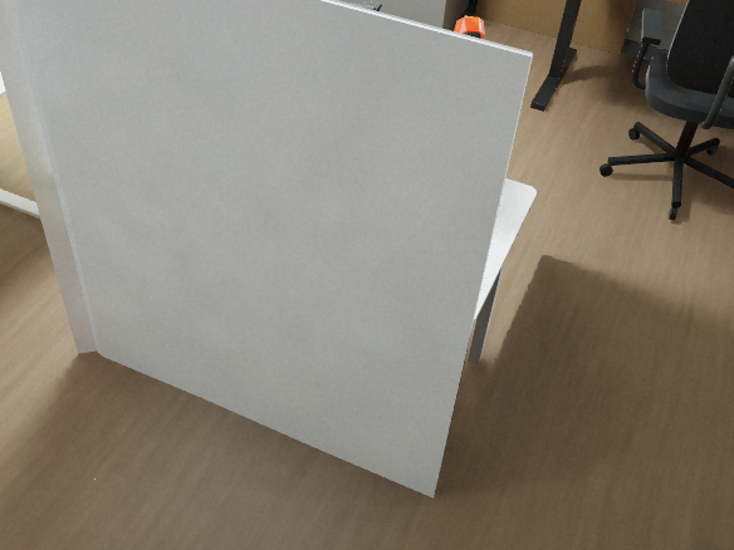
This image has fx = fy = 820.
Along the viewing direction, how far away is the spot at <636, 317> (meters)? ~3.0 metres.
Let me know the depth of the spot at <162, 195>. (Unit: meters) ~2.1 metres.
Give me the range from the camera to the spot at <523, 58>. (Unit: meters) ~1.5 metres.
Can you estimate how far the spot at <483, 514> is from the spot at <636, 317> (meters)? ~1.1 metres.
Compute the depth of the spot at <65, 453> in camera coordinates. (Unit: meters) ~2.5 metres.
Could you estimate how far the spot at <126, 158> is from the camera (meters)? ~2.1 metres.
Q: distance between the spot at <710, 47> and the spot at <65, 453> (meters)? ~2.6 metres.
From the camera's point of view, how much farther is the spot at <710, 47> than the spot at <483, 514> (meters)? ~0.6 metres.
